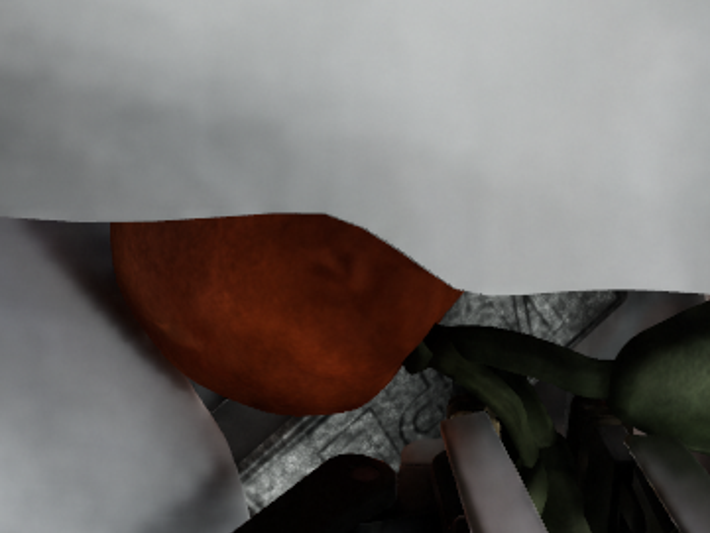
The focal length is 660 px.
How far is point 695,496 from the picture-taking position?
0.320ft

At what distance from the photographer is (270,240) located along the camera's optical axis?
10.4 centimetres

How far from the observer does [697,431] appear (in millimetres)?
124

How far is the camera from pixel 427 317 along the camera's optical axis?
0.118 metres

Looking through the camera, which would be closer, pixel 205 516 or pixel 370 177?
pixel 370 177

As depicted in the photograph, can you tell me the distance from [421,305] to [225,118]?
0.256 feet

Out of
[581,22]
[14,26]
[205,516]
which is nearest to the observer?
[14,26]

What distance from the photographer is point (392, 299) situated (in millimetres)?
110

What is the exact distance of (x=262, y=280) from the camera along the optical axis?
0.345 feet

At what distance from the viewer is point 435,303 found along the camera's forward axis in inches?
4.65

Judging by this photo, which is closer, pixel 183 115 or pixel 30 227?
pixel 183 115

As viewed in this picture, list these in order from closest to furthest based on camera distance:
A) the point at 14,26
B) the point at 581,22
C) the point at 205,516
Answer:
the point at 14,26
the point at 581,22
the point at 205,516

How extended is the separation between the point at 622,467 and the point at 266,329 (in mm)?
73

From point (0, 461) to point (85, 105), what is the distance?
72mm

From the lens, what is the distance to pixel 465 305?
6.93 inches

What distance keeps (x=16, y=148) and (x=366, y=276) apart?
0.074 m

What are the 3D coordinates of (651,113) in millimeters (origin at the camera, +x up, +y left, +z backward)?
(14, -28, -61)

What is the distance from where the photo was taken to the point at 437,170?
50 mm

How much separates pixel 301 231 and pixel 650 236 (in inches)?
2.17

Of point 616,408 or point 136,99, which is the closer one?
point 136,99

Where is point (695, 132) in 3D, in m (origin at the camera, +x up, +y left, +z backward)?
(0.013, -0.032, -0.062)

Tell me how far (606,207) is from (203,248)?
2.65 inches

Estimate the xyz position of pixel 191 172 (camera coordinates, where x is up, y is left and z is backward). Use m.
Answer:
(0.006, 0.010, -0.040)
